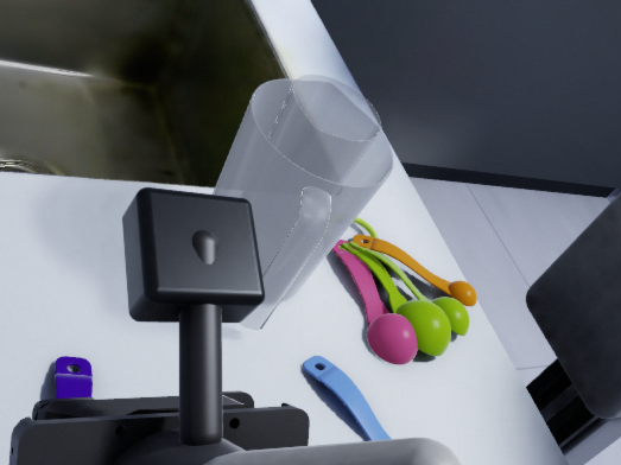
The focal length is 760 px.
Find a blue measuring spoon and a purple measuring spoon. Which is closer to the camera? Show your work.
Blue measuring spoon: pixel (375, 432), depth: about 46.8 cm
Purple measuring spoon: pixel (83, 378), depth: about 39.3 cm
Depths: 39.3 < 46.8
Answer: purple measuring spoon
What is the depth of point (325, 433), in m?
0.454
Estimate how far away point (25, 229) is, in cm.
44.8
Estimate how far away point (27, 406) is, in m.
0.377
